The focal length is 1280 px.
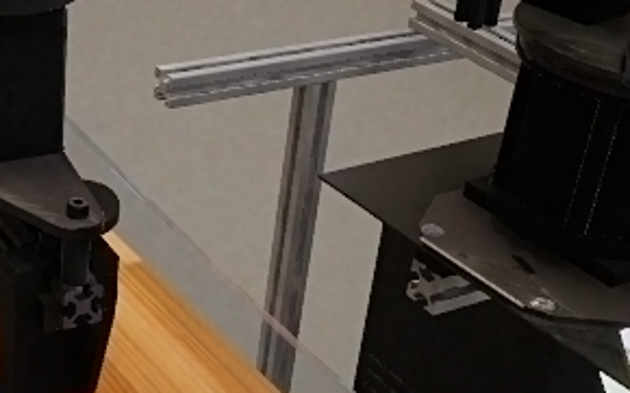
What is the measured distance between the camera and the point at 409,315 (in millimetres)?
844

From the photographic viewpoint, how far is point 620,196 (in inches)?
20.53

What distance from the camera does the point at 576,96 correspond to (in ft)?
1.681

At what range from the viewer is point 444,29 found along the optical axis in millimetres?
851

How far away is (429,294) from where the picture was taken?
23.32 inches

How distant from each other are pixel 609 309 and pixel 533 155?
70 millimetres

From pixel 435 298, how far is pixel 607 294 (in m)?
0.096

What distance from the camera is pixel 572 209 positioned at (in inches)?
20.67

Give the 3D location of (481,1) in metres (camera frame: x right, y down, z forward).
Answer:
(0.102, -0.121, 0.812)

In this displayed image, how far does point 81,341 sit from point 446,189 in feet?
0.979

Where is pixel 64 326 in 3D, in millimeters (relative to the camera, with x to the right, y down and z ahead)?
(-58, 30, 294)

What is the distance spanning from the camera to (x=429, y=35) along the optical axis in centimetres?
85.5

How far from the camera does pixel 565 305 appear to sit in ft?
1.669

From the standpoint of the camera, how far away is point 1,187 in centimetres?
29.4

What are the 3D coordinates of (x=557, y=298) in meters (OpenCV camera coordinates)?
(0.094, 0.040, 0.512)
